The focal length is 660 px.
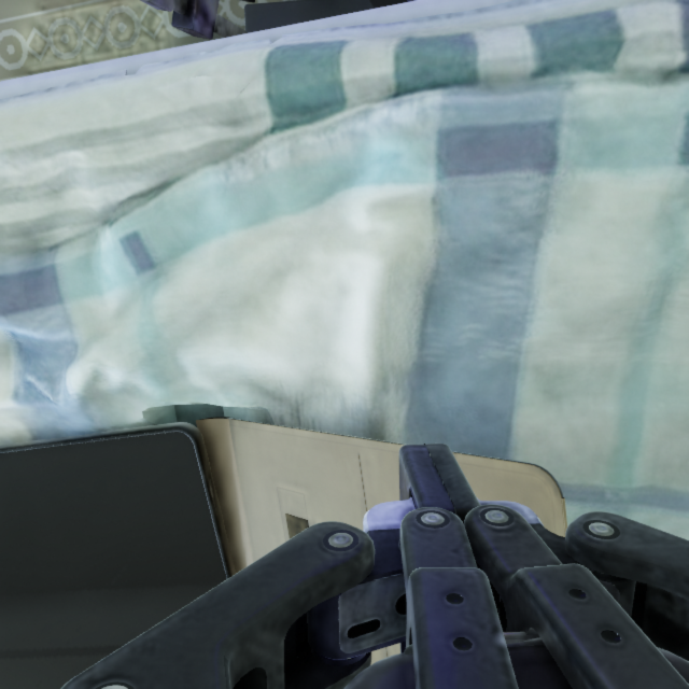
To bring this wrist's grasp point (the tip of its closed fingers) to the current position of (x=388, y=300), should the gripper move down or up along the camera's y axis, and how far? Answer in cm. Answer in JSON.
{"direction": "up", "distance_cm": 5.8}

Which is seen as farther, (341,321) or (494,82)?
(341,321)

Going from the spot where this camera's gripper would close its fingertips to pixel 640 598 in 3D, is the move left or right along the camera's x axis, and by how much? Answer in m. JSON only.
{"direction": "right", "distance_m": 0.036}

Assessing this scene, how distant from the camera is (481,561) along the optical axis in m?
0.12

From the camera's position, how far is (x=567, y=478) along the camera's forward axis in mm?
361

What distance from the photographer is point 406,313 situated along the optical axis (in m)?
0.35

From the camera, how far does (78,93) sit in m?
0.38

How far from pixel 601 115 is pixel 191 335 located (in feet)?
0.80

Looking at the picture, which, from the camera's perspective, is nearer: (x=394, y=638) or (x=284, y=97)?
(x=394, y=638)

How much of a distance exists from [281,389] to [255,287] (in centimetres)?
6.2

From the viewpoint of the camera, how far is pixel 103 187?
369mm

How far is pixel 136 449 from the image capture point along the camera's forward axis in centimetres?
41.6

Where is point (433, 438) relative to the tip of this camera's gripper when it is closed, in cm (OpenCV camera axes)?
(3.1, 1.8, 20.6)

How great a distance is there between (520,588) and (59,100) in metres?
0.39

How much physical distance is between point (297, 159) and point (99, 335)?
0.510 ft

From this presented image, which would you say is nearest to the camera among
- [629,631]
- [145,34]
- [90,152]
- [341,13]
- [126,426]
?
[629,631]

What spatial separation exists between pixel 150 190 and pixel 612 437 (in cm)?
28.7

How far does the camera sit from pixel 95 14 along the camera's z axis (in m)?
1.32

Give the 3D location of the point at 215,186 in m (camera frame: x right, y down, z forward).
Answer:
(-0.069, -0.085, 0.354)

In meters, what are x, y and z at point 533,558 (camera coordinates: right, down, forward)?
(0.032, 0.036, 0.111)

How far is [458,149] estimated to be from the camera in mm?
321

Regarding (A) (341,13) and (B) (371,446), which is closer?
(B) (371,446)

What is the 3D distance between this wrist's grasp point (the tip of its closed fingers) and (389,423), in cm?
19.0

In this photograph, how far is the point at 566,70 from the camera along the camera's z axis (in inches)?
12.15

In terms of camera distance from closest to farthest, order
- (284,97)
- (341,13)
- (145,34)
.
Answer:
1. (284,97)
2. (341,13)
3. (145,34)

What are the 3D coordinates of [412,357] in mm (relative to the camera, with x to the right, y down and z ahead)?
(38, 7, 363)

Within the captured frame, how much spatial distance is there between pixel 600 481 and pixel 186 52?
0.34 m
